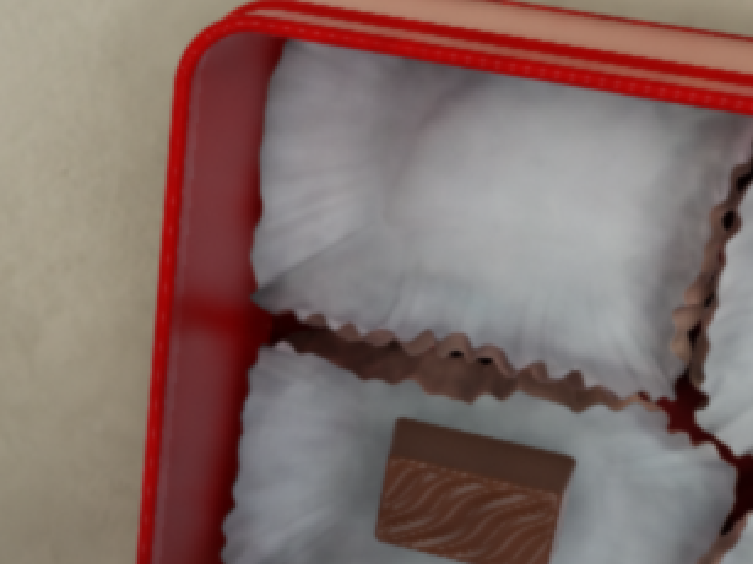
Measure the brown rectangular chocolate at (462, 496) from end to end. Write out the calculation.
True size ≈ 3.4 cm
Endpoints: (382, 478), (563, 520)
Apparent size = sqrt((563 - 382)^2 + (520 - 478)^2) = 186 px
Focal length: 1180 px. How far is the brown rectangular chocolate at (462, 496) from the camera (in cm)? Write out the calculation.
Depth = focal length * true size / apparent size = 1180 * 3.4 / 186 = 21.6 cm
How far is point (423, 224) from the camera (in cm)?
22.0
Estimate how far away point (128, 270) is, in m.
0.24
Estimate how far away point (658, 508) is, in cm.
22.3
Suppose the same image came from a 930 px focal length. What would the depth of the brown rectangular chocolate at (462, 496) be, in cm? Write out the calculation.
Depth = focal length * true size / apparent size = 930 * 3.4 / 186 = 17.0 cm
